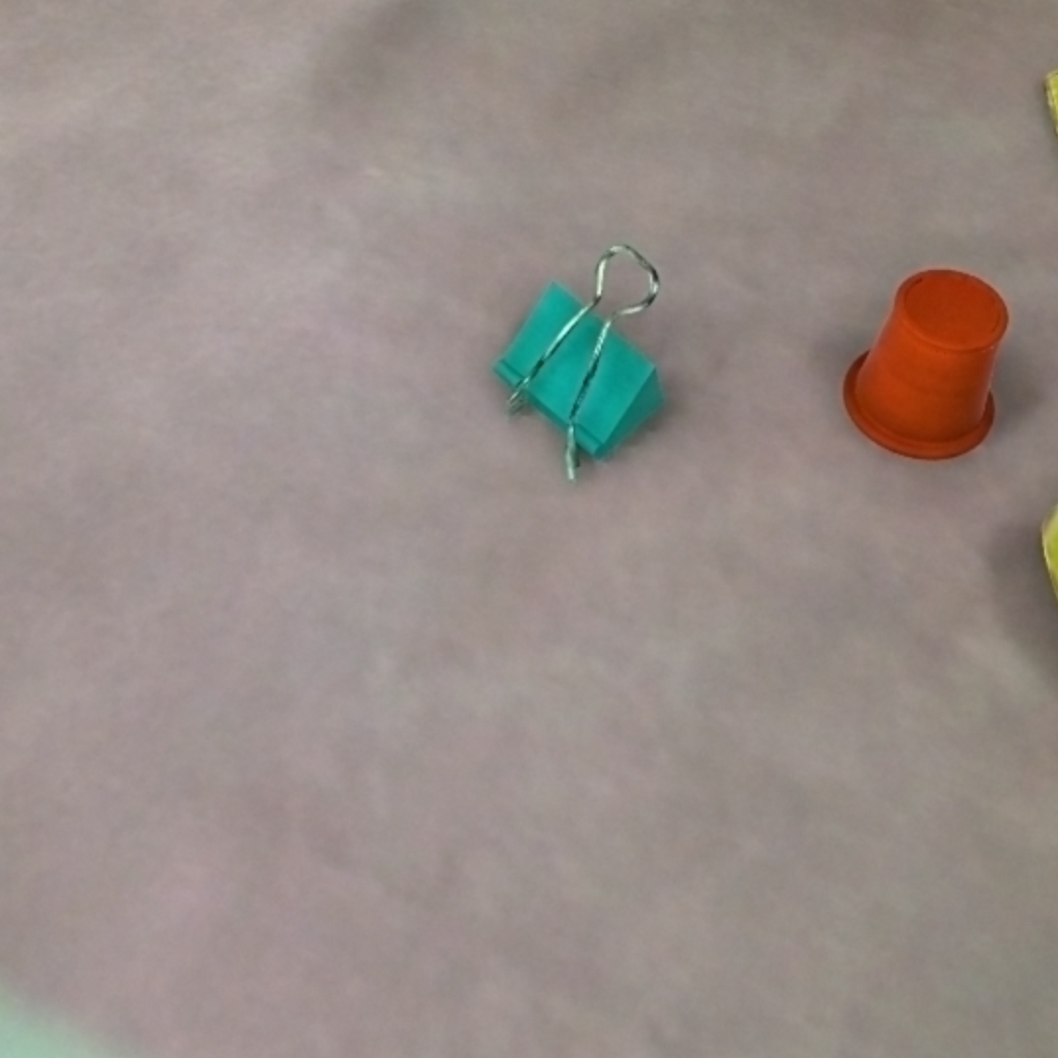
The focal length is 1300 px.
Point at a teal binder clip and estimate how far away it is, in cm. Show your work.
Pixel: (599, 371)
Edge pixels: (540, 299), (646, 417)
Span in pixels = sqrt((646 - 540)**2 + (417 - 299)**2) = 159 px
Real span ~ 3.3 cm
Depth = focal length * real span / span in pixels = 1300 * 3.3 / 159 = 27.0 cm
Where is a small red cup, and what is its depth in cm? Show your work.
Pixel: (938, 387)
Edge pixels: (910, 456), (937, 270)
Span in pixels = sqrt((937 - 910)**2 + (456 - 270)**2) = 188 px
Real span ~ 3.8 cm
Depth = focal length * real span / span in pixels = 1300 * 3.8 / 188 = 26.3 cm
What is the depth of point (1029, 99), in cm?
33.9
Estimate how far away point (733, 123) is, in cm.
33.1
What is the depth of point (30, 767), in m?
0.22
